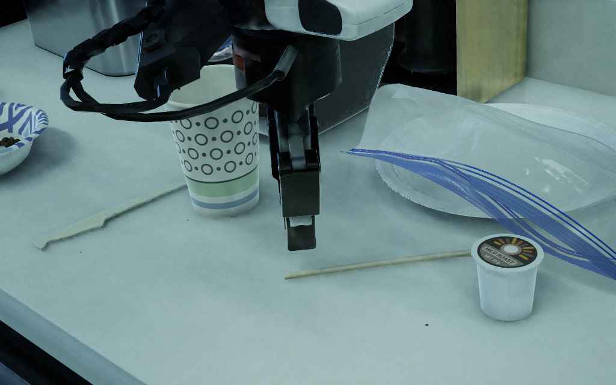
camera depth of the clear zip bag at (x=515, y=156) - 0.70 m
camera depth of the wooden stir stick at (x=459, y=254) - 0.75 m
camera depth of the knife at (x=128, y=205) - 0.87 m
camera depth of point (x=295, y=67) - 0.62 m
